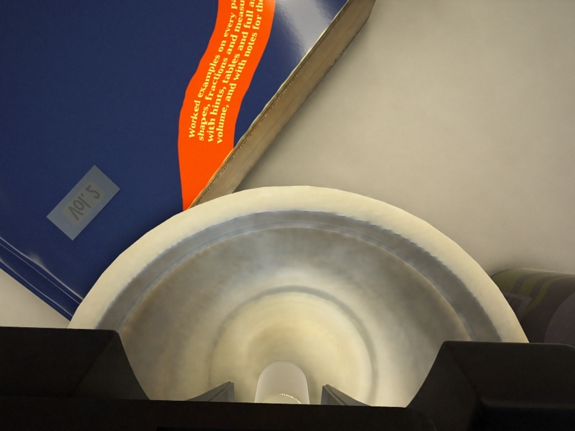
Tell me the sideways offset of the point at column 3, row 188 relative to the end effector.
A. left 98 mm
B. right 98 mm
A
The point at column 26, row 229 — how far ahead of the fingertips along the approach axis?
10 mm
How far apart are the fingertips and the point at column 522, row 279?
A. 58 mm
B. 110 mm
B
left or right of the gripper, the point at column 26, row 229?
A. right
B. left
B
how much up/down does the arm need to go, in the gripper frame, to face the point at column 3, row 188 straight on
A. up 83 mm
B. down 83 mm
A
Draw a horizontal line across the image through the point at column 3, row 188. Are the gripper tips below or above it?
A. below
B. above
A
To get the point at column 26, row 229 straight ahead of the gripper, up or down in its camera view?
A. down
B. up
B
